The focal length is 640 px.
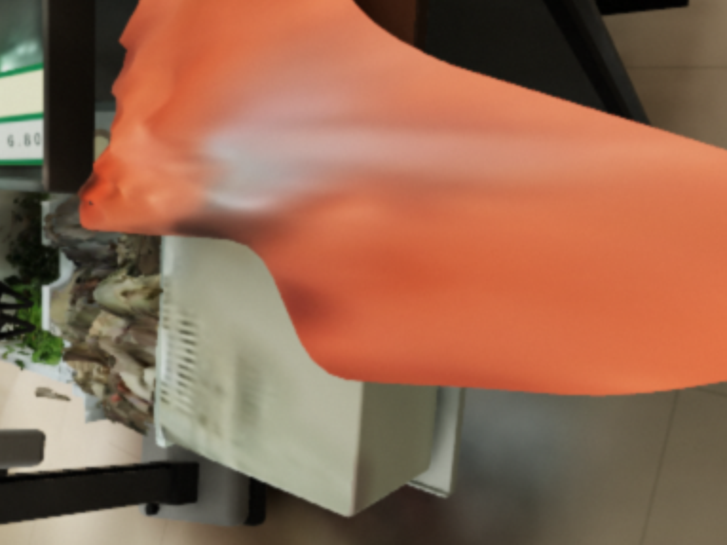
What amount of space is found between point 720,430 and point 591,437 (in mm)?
300

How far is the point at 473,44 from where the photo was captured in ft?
4.116

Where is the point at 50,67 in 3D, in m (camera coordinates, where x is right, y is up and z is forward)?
(-0.477, 0.311, 1.011)

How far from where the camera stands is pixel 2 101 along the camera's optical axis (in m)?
1.176

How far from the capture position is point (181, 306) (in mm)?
1112

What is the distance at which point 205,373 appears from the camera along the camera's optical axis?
1.084 metres

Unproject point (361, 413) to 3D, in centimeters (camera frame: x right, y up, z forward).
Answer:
(-0.2, -20.1, 89.6)

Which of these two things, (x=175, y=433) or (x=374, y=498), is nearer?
(x=374, y=498)

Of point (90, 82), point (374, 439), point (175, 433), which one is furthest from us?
point (175, 433)

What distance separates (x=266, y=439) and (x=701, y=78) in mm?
1405

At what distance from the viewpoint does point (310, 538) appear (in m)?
2.011

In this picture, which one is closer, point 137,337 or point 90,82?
point 90,82

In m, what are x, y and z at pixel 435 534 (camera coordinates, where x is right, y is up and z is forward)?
(0.207, -0.751, 1.777)

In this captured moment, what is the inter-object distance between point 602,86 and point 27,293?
1496 millimetres

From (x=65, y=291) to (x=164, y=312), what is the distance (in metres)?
0.382

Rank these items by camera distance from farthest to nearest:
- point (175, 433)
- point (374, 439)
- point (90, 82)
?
point (175, 433) > point (90, 82) > point (374, 439)

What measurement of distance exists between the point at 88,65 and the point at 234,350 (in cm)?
51.3

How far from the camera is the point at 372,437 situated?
92.7 cm

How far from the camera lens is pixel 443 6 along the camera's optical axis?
3.746 ft

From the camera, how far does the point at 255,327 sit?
1009 mm

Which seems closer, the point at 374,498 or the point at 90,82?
the point at 374,498

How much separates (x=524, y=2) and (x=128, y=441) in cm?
224.8

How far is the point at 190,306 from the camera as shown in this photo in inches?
43.21
